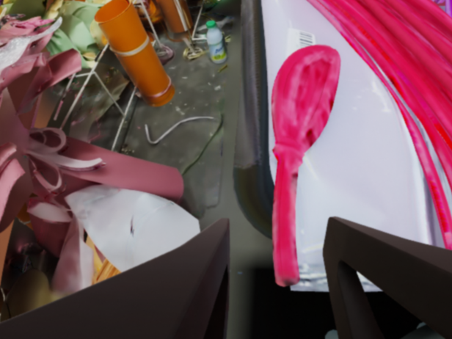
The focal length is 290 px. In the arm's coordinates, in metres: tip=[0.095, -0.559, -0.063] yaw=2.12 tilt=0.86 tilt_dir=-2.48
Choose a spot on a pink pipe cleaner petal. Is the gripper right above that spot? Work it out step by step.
Pink pipe cleaner petal: at (299, 92)
Going straight down, the gripper lands at: (278, 248)
Offset right in the picture ≈ 0.015 m
Offset up in the picture ≈ 0.075 m
Picture right, in the arm's axes = (cos(yaw), sin(yaw)) = (cos(2.12), sin(2.12)) = (-0.522, 0.853)
Picture up, in the arm's axes = (-sin(yaw), cos(yaw)) = (-0.853, -0.522)
Move = offset right × picture right + offset up × picture up = 0.015 × (-0.522, 0.853) + 0.075 × (-0.853, -0.522) = (-0.072, -0.026) m
Target = tip + move = (0.095, -0.559) + (-0.072, -0.026) = (0.023, -0.585) m
Length of the move = √((-0.072)² + (-0.026)²) = 0.077 m
Lined up (within 0.02 m)? 0.077 ≥ 0.02, so no
